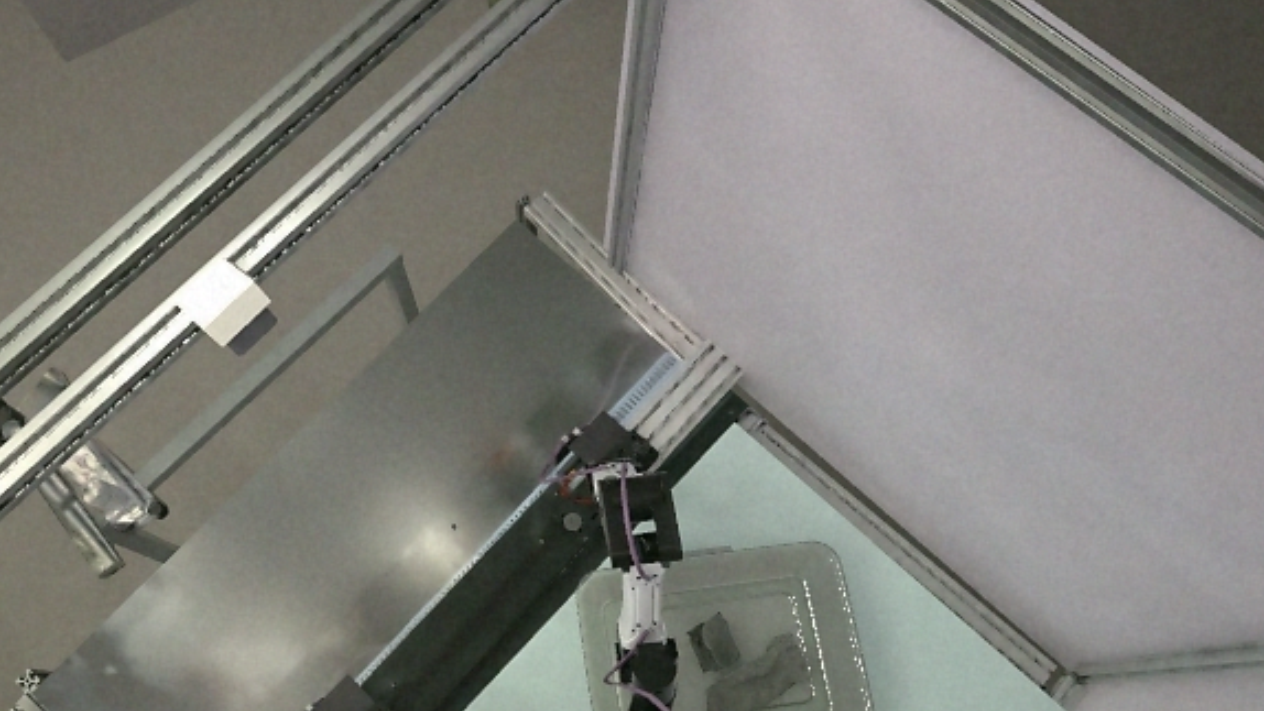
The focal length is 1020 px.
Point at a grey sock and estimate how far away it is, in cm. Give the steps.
Location: (776, 668)
Endpoints: (706, 708), (801, 652)
Size in the image = √((801 − 706)² + (708 − 652)²) = 110 px
Real size ≈ 17.6 cm
Depth = focal length × real size / size in the image = 1020 × 17.6 / 110 = 163.2 cm
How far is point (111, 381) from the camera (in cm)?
77.0
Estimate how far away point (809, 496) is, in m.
1.717
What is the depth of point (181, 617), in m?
1.681
